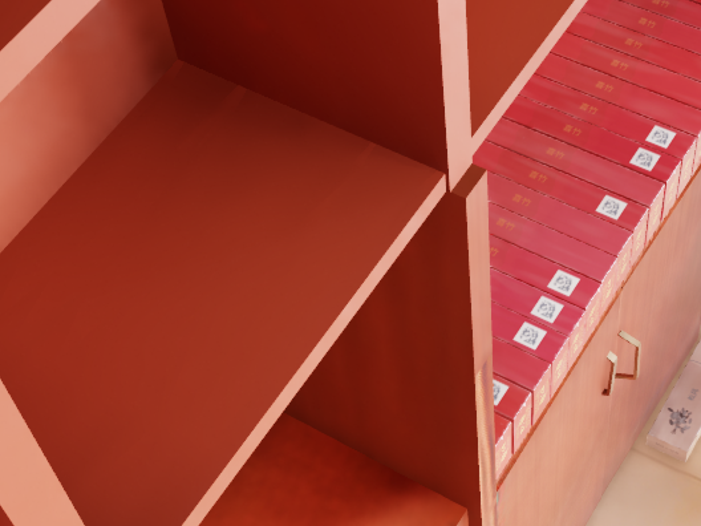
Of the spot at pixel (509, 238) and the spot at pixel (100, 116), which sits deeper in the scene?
The spot at pixel (509, 238)
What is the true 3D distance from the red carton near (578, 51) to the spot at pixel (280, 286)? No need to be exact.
1.1 m
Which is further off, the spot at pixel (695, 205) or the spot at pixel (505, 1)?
The spot at pixel (695, 205)
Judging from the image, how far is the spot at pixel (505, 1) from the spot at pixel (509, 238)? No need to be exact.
0.6 m
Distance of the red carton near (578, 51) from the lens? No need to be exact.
2.1 m
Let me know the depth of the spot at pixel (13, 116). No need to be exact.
1.2 m
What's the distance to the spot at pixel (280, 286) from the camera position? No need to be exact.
1.2 m
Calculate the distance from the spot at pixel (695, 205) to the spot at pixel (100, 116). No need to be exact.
1.2 m
